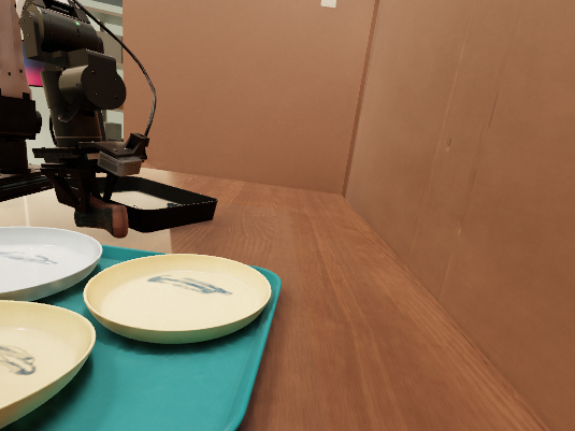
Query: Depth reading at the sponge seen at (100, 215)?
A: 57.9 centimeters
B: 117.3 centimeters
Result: A
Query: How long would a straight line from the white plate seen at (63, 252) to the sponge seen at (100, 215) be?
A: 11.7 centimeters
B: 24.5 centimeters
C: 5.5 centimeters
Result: A
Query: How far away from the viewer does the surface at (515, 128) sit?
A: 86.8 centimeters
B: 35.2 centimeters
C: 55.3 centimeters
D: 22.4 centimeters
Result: B
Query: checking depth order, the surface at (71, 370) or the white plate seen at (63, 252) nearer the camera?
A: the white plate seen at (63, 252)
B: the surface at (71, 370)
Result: B
